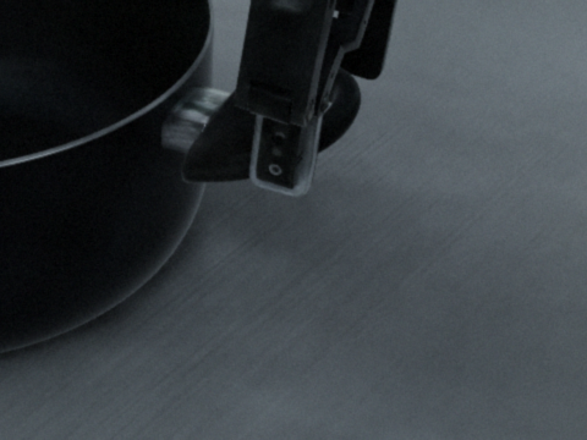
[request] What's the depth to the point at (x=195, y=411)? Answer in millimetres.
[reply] 552
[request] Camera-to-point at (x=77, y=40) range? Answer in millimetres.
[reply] 717
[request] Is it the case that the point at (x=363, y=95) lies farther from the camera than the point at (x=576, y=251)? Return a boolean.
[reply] True
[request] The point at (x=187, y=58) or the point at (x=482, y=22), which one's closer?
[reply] point at (x=187, y=58)
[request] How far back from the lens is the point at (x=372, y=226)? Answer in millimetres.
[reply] 657
